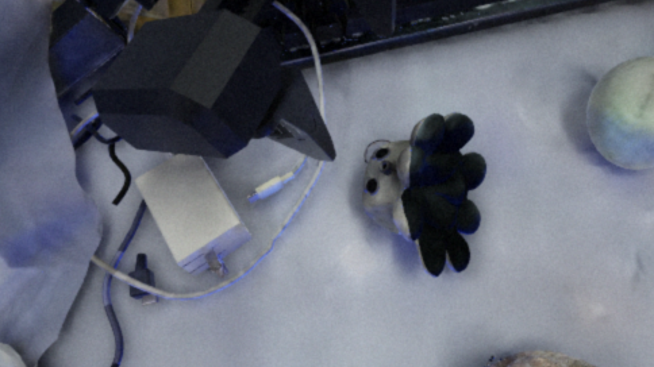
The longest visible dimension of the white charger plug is 8 cm.
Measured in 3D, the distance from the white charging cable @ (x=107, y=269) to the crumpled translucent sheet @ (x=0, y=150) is 9 cm.
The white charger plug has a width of 4 cm.
